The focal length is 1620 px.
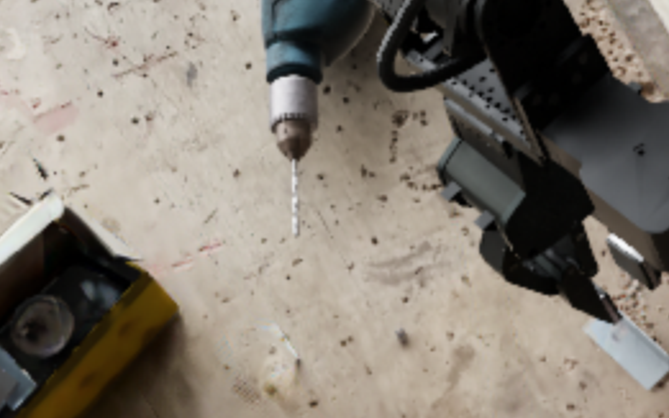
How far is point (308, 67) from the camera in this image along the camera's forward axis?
0.883 metres

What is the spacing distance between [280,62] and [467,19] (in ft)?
0.977

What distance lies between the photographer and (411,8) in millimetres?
598

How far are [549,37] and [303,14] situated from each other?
29.1 cm

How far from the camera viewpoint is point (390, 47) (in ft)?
1.971

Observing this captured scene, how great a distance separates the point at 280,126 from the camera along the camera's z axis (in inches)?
34.38

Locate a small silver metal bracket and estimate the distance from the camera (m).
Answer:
(639,357), 0.820 m

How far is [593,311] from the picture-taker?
0.761m

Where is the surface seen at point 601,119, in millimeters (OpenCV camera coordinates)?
(102, -34, 615)

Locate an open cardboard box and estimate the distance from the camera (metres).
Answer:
(108,306), 0.858 metres

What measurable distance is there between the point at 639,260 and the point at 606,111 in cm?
17.0

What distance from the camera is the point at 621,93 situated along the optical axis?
61.8cm

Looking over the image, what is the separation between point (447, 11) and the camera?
603mm

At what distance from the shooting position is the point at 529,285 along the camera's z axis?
736mm

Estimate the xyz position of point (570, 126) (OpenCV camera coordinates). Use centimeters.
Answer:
(9.0, -3.1, 61.8)

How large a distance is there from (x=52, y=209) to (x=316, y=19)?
0.183 m
